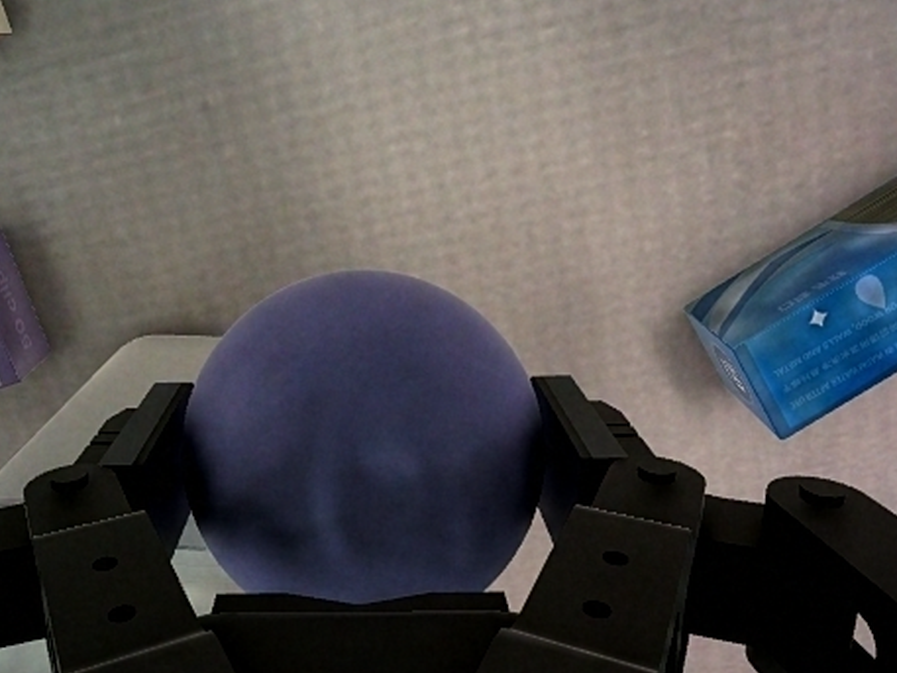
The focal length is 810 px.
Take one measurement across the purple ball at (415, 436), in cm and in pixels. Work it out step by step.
Physical size ≈ 5.8 cm
Edges: (182, 436), (543, 436)
Size in pixels = 543 - 182 = 361 px
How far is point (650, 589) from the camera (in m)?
0.075
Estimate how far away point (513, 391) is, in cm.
12.8
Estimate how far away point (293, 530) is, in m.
0.117
